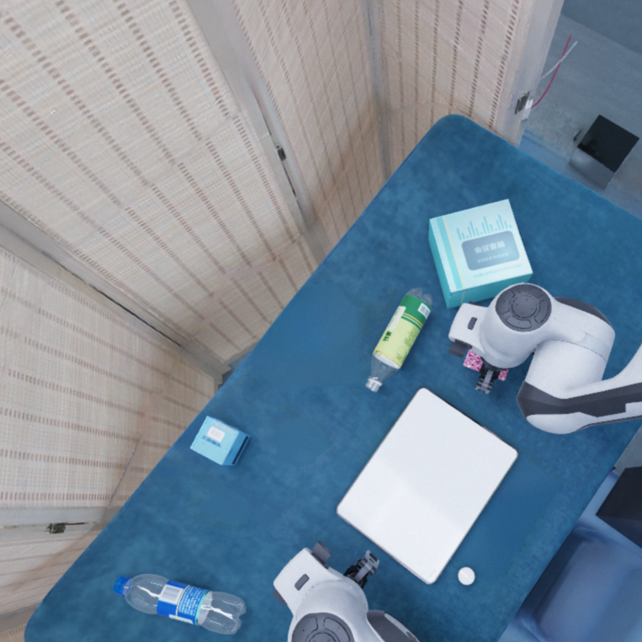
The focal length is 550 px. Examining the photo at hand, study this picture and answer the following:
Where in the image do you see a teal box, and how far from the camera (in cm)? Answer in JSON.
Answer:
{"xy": [473, 269], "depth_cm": 103.0}

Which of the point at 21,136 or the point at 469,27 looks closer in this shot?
the point at 21,136

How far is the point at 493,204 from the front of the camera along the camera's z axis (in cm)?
106.3

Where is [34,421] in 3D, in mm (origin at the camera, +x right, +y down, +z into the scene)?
(-484, 172, 972)

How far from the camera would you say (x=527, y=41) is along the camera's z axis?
1005mm

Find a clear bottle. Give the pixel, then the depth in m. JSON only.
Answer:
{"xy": [391, 346], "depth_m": 1.044}

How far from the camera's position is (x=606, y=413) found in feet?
2.08

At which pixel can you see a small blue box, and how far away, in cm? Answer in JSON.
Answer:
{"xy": [219, 443], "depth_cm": 101.3}

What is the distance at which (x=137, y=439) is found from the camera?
1.30 metres

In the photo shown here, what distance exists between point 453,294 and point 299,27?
1.927 feet

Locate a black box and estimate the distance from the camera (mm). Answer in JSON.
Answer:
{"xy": [611, 150], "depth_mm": 1866}

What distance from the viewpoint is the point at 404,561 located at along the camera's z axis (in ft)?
3.20

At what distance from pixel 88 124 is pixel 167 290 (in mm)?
527

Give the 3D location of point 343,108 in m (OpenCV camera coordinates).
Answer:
(0.060, -0.536, 1.429)

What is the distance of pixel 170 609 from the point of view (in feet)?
3.16

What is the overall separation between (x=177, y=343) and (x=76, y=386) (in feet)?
1.65

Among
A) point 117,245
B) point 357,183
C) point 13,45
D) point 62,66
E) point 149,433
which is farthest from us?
point 357,183

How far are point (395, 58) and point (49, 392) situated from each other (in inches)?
44.08

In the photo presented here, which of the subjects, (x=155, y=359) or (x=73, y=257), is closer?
(x=73, y=257)

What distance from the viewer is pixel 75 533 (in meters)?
1.09

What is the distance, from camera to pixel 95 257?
3.750 feet

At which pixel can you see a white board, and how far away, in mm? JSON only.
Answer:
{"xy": [444, 471], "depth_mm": 1012}
